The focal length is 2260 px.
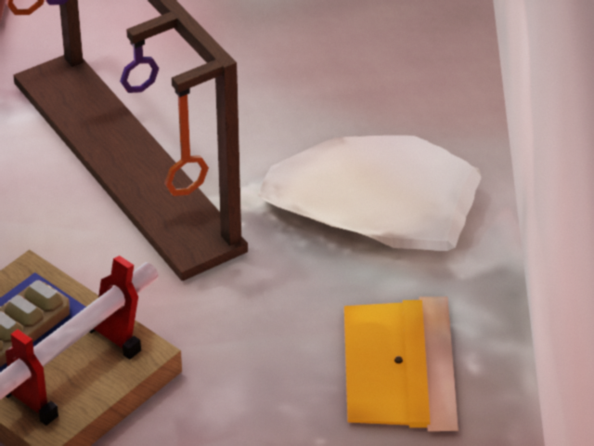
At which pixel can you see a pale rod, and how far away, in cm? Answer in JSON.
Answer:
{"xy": [68, 332], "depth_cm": 235.5}

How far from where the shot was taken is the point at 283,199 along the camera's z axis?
2.621 m

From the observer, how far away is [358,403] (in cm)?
241.3

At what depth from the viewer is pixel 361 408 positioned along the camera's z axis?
94.82 inches

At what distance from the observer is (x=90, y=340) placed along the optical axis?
8.005ft

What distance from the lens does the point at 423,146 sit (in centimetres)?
264.3

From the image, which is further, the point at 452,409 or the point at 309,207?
the point at 309,207

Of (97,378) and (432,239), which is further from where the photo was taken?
(432,239)

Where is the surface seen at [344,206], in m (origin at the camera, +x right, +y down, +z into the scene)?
(0.055, -0.019, 2.591)

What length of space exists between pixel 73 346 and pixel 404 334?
36.2 centimetres

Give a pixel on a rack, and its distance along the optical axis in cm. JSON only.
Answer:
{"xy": [207, 239], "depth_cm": 258.1}

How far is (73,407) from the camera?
2.371 m

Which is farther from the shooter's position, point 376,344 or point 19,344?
point 376,344

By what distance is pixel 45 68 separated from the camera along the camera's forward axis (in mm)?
2800

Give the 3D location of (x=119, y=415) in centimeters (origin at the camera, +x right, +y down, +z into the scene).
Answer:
(-18.8, 20.4, 239.3)

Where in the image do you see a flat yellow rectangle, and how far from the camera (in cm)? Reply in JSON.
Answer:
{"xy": [385, 348], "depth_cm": 247.1}

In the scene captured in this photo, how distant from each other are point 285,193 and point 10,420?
0.459 meters

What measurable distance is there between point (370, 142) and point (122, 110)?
313 millimetres

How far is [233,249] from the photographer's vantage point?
2.569m

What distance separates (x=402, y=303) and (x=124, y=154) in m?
0.400
